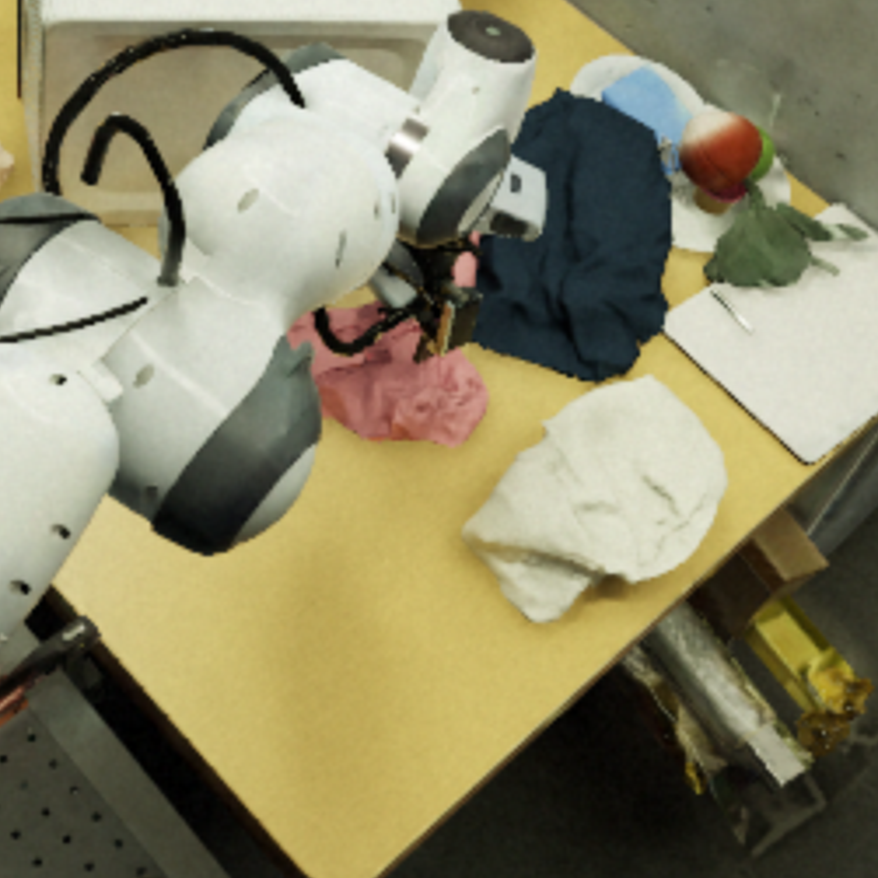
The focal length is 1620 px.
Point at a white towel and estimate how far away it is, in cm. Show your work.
Position in the image: (606, 449)
Endpoints: (542, 428), (653, 576)
Apparent span = sqrt((653 - 542)^2 + (576 - 428)^2) = 185 px
True span: about 15.4 cm
Distance from the camera = focal length * true span / apparent span = 1620 * 15.4 / 185 = 134.9 cm
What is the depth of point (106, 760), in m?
1.197
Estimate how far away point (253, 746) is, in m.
1.224
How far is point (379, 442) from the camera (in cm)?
142.4
